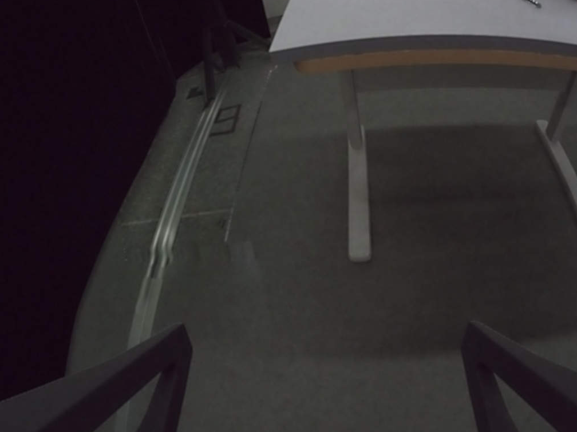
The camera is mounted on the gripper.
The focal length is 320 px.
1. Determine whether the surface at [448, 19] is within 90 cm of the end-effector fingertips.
Yes.
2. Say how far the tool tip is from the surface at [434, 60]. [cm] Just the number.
32.3
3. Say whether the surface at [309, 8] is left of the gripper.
Yes.
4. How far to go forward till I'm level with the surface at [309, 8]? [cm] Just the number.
38.5
